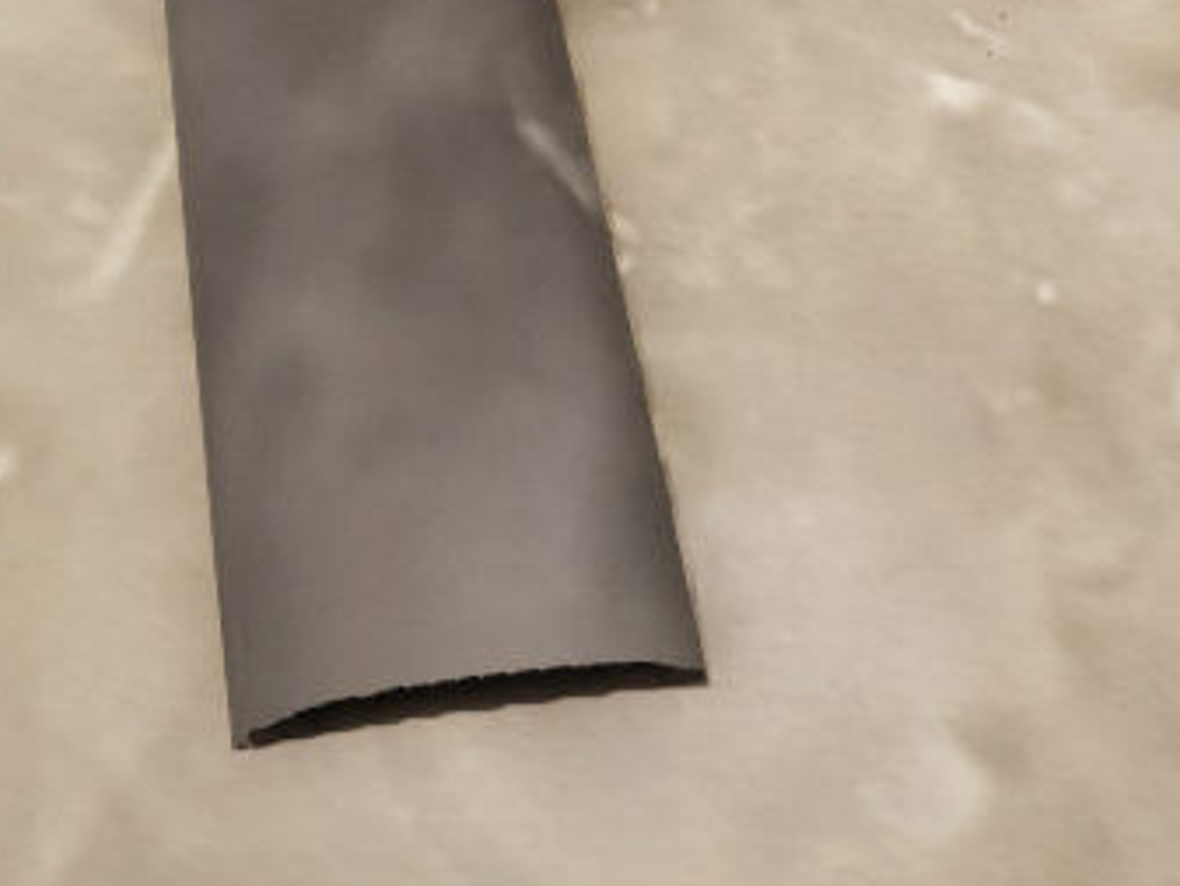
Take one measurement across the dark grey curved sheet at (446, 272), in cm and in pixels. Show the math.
Actual size ~ 5.0 cm
Edge pixels: (193, 314), (612, 245)
Size in pixels = sqrt((612 - 193)**2 + (314 - 245)**2) = 425 px
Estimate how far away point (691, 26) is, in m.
0.247
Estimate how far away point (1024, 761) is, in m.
0.199
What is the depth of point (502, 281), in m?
0.205
